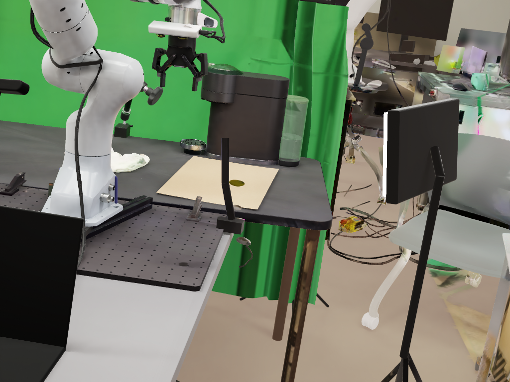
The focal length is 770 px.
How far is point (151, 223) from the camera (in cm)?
195.3
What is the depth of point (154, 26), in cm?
196.9
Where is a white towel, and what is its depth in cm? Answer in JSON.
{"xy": [133, 160], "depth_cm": 241.4}
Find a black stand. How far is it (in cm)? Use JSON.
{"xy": [125, 115], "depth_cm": 276.9}
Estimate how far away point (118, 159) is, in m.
2.408
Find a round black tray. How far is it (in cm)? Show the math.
Pixel: (187, 150)
Edges: (181, 146), (205, 146)
Size in pixels = 205 - 181 = 24 px
Real size ≈ 8.4 cm
Distance from the camera = focal length × real size / size in pixels = 770 × 8.4 / 24 = 269.5 cm
